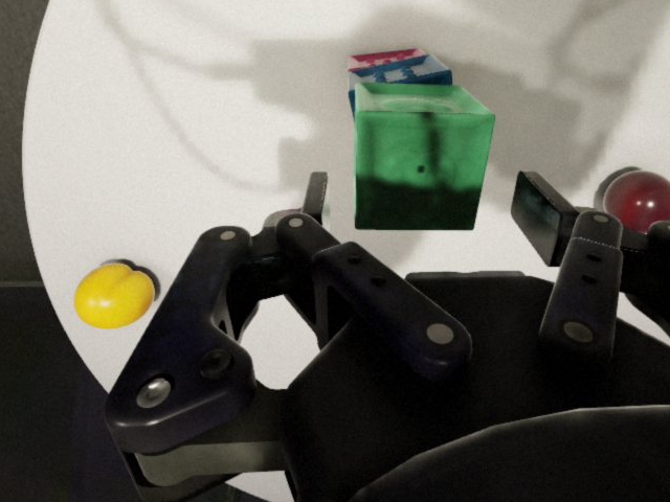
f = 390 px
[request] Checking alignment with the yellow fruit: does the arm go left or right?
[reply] left
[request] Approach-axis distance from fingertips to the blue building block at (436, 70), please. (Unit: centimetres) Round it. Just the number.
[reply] 6
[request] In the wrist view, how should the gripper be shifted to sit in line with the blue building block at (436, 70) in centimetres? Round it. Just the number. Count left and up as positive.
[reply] -2, 4
